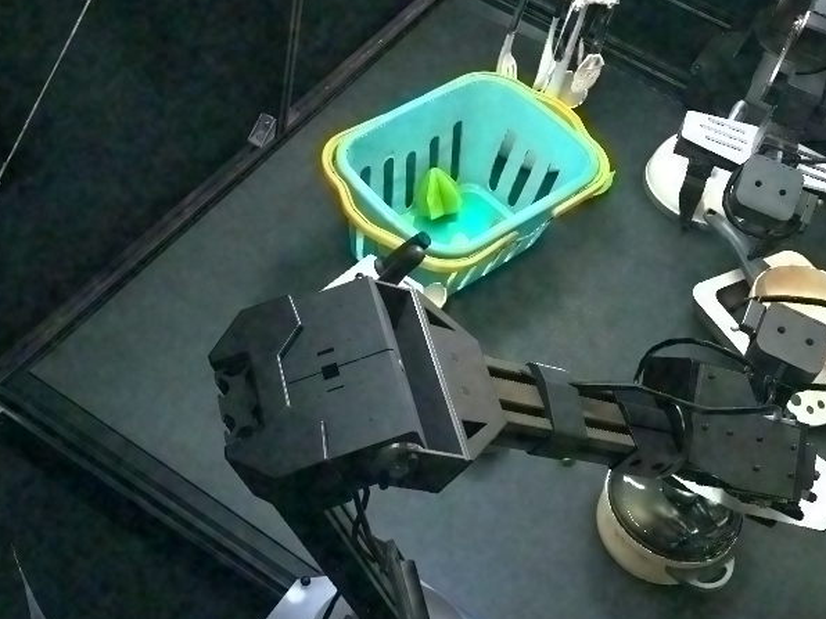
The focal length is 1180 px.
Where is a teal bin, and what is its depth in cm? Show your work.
Location: (555, 128)
Edge pixels: (349, 235), (583, 126)
Apparent span = √((583 - 349)² + (235 - 126)²) = 258 px
Real span ≈ 26.3 cm
Depth = focal length · real span / apparent span = 1180 · 26.3 / 258 = 120.3 cm
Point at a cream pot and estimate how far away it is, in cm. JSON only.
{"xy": [683, 573], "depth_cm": 96.1}
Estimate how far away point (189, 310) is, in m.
1.129
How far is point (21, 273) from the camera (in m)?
1.011
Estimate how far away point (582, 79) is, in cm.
129.5
